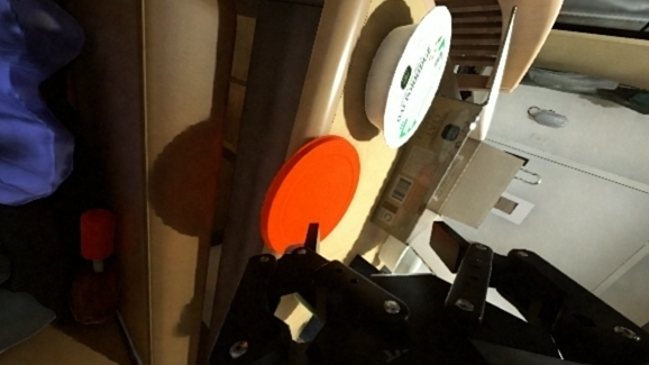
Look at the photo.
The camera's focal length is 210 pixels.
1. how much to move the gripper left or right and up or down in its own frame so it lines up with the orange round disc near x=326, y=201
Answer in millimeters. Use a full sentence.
The sideways and vertical offset from the gripper's axis to the orange round disc near x=326, y=201 is 42 mm to the left and 13 mm down.
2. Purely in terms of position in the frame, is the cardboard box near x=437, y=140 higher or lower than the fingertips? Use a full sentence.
The cardboard box near x=437, y=140 is higher in the frame.
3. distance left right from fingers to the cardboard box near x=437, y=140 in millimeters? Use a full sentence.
Lining my fingers up with the cardboard box near x=437, y=140 takes a sideways move of 158 mm to the right.
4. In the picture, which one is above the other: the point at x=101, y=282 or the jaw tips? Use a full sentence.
The jaw tips appear above the point at x=101, y=282 in the picture.
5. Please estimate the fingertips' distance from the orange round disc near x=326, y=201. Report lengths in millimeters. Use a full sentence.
The distance from the fingertips to the orange round disc is 108 mm.
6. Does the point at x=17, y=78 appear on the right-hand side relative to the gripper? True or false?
False
